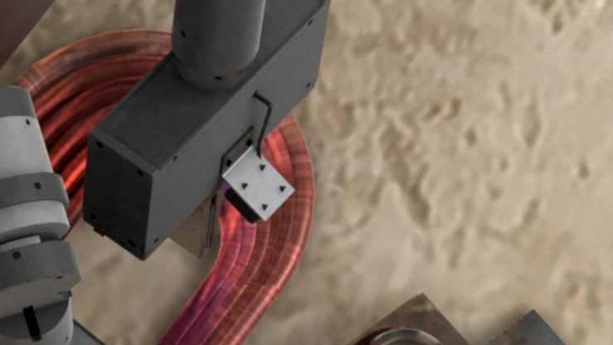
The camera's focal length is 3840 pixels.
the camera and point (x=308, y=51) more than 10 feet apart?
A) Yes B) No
B
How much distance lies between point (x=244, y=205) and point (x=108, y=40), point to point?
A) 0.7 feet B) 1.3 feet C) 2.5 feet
A
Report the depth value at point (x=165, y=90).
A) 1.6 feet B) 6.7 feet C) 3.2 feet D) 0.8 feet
B
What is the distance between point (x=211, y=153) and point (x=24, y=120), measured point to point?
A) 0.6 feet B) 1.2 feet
A
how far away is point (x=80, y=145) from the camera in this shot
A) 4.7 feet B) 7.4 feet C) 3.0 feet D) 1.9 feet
B
